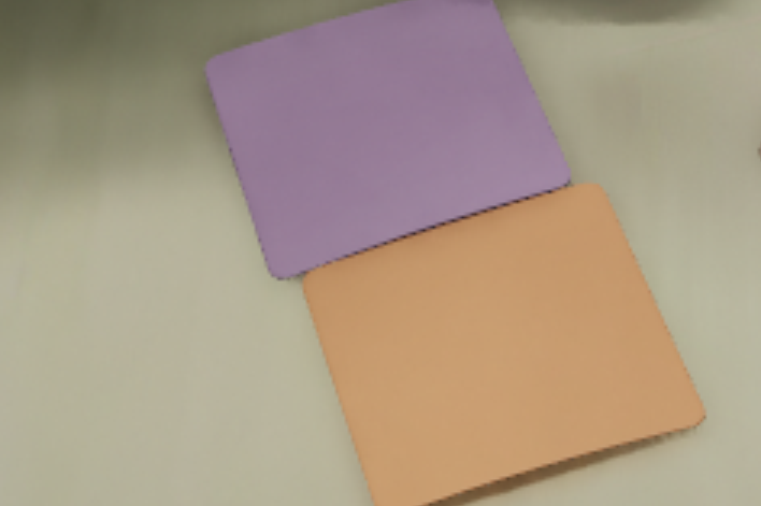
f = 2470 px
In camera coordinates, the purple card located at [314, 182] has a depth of 78.8 centimeters.
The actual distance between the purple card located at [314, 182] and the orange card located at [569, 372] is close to 11.4 centimeters.
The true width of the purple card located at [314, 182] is 10.0 centimeters.
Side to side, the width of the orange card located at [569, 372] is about 9.9 centimeters.
